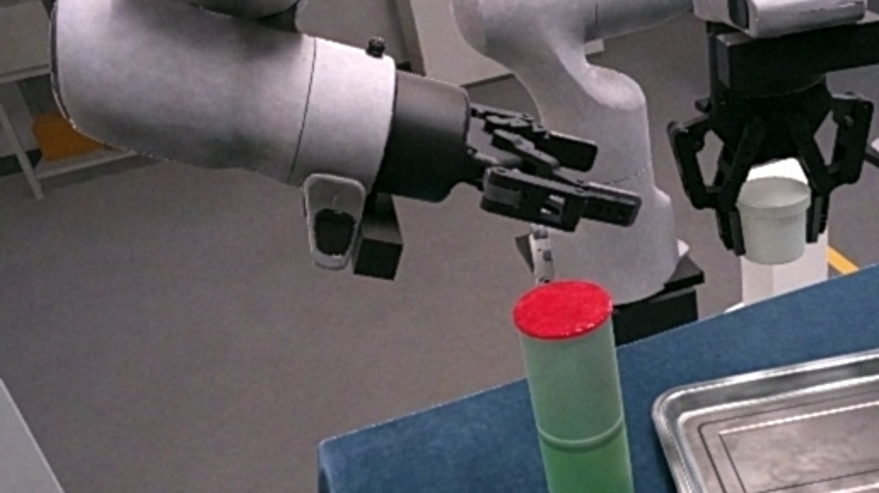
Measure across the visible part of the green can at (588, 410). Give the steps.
Real size ≈ 6.5 cm
Endpoints: (536, 421), (622, 404)
Apparent size = √((622 − 536)² + (421 − 404)²) = 88 px
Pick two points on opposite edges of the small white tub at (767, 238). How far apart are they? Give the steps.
Real size ≈ 4.2 cm
Endpoints: (744, 240), (805, 237)
Apparent size = √((805 − 744)² + (240 − 237)²) = 61 px
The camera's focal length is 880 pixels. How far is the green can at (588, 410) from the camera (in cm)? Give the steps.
Depth = focal length × real size / apparent size = 880 × 6.5 / 88 = 65.0 cm
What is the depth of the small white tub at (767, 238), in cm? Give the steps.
Depth = focal length × real size / apparent size = 880 × 4.2 / 61 = 60.6 cm
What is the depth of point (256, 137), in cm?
47.9
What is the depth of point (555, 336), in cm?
58.7
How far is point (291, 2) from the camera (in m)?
0.50
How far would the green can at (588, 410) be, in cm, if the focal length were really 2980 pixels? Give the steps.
Depth = focal length × real size / apparent size = 2980 × 6.5 / 88 = 220.1 cm
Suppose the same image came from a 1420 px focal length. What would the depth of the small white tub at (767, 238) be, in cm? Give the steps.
Depth = focal length × real size / apparent size = 1420 × 4.2 / 61 = 97.8 cm
